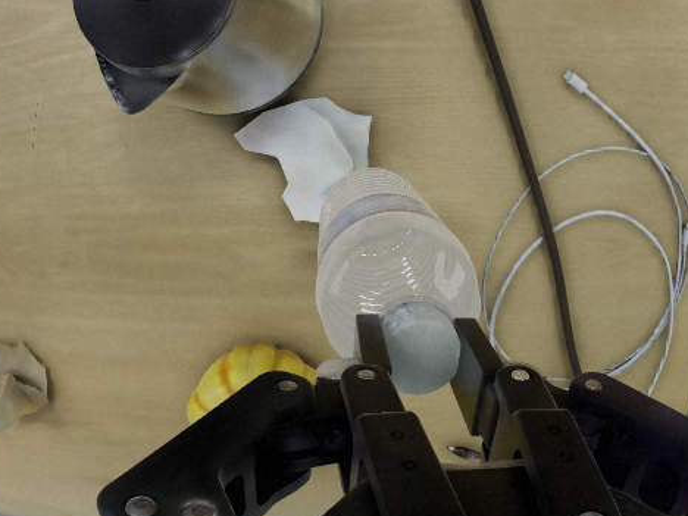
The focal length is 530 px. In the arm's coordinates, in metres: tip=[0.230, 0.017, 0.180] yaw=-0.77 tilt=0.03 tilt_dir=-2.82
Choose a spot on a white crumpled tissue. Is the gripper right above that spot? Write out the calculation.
White crumpled tissue: pixel (313, 153)
Spot straight below the gripper: (377, 212)
Gap right in the picture ≈ -0.044 m
Gap up in the picture ≈ 0.025 m
Picture right, in the arm's axes = (cos(yaw), sin(yaw)) = (cos(-0.77), sin(-0.77)) = (0.718, -0.696)
Picture up, in the arm's axes = (-sin(yaw), cos(yaw)) = (0.696, 0.718)
Move = gap right × picture right + gap up × picture up = -0.044 × (0.718, -0.696) + 0.025 × (0.696, 0.718) = (-0.014, 0.049) m
Target = tip + move = (0.230, 0.017) + (-0.014, 0.049) = (0.216, 0.066) m
Length of the move = √((-0.014)² + 0.049²) = 0.051 m
Lined up (within 0.02 m)? 0.051 ≥ 0.02, so no
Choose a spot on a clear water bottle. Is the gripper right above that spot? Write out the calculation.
Clear water bottle: pixel (384, 249)
Spot straight below the gripper: (377, 212)
Gap right in the picture ≈ -0.010 m
Gap up in the picture ≈ 0.023 m (measured parallel to the ground, though from here the point appears below the landing spot)
Picture right, in the arm's axes = (cos(yaw), sin(yaw)) = (cos(-0.77), sin(-0.77)) = (0.718, -0.696)
Picture up, in the arm's axes = (-sin(yaw), cos(yaw)) = (0.696, 0.718)
Move = gap right × picture right + gap up × picture up = -0.010 × (0.718, -0.696) + 0.023 × (0.696, 0.718) = (0.009, 0.023) m
Target = tip + move = (0.230, 0.017) + (0.009, 0.023) = (0.239, 0.040) m
Length of the move = √(0.009² + 0.023²) = 0.025 m
Lined up (within 0.02 m)? 0.025 ≥ 0.02, so no
